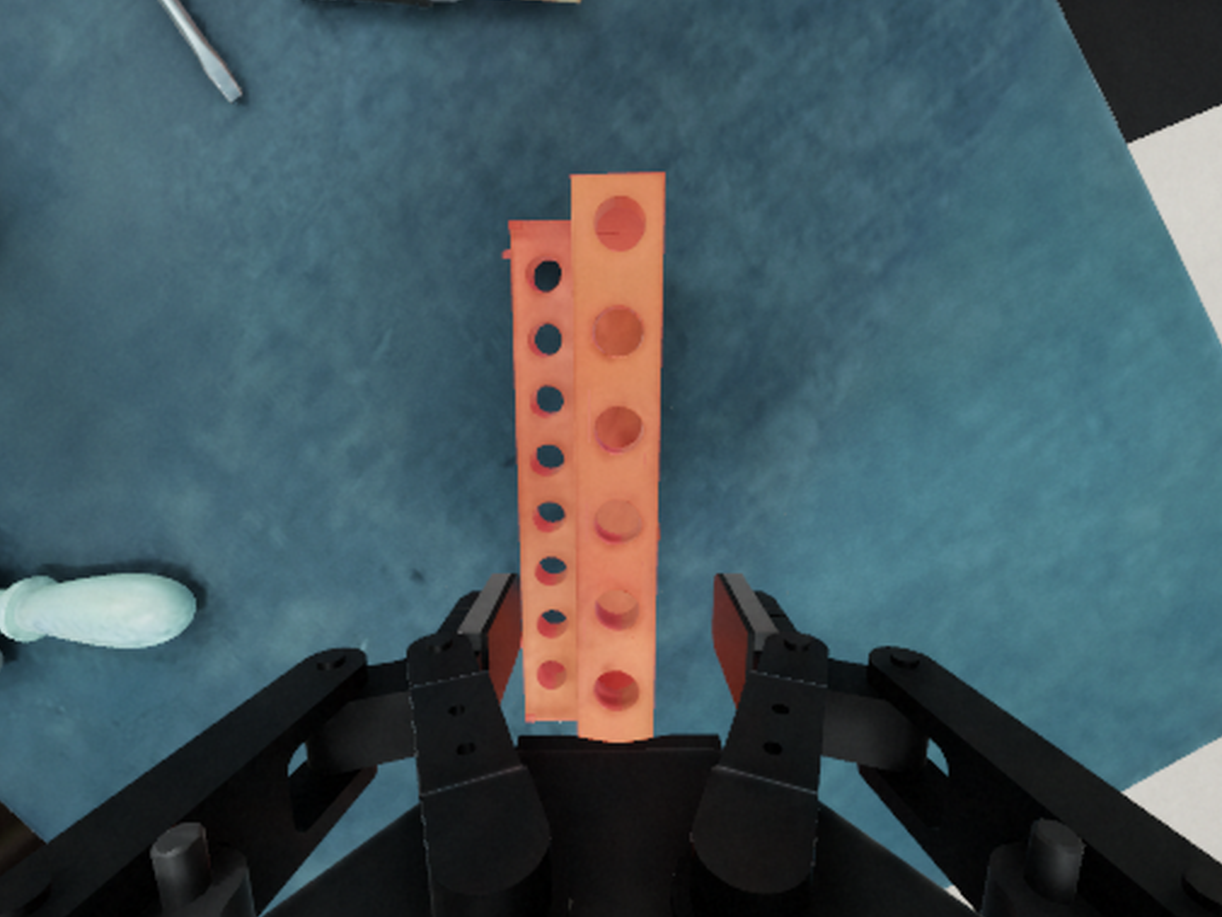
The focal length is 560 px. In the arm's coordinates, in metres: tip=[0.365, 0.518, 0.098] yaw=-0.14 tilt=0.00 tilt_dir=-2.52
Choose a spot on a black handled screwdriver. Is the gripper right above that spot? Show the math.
Black handled screwdriver: pixel (192, 32)
Where the gripper would land: (617, 511)
Offset right in the image ≈ -0.157 m
Offset up in the image ≈ 0.184 m
Image right, in the arm's axes = (cos(yaw), sin(yaw)) = (cos(-0.14), sin(-0.14)) = (0.990, -0.140)
Image up, in the arm's axes = (-sin(yaw), cos(yaw)) = (0.140, 0.990)
Move = offset right * image right + offset up * image up = -0.157 * (0.990, -0.140) + 0.184 * (0.140, 0.990) = (-0.130, 0.204) m
Target = tip + move = (0.365, 0.518) + (-0.130, 0.204) = (0.235, 0.722) m
Length of the move = sqrt((-0.130)^2 + 0.204^2) = 0.242 m
Lined up (within 0.02 m)? 0.242 >= 0.02, so no
